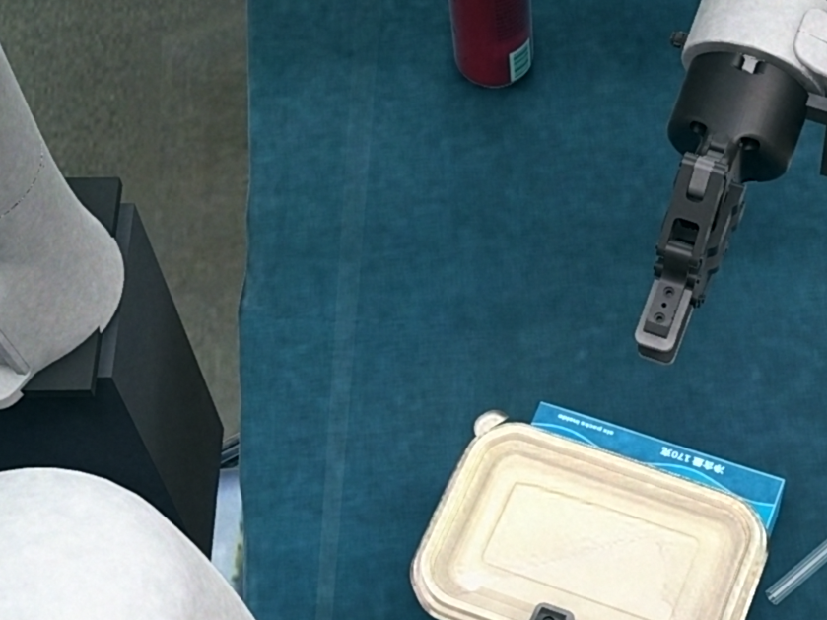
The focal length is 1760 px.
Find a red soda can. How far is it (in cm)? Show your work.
Pixel: (498, 21)
Opposite edges: (452, 34), (532, 30)
Size in pixels = √((532 − 452)² + (34 − 30)²) = 80 px
True size ≈ 5.6 cm
Distance = focal length × true size / size in pixels = 1760 × 5.6 / 80 = 123.2 cm
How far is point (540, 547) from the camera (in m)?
0.98
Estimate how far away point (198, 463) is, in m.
1.42
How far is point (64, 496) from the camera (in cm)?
44.3
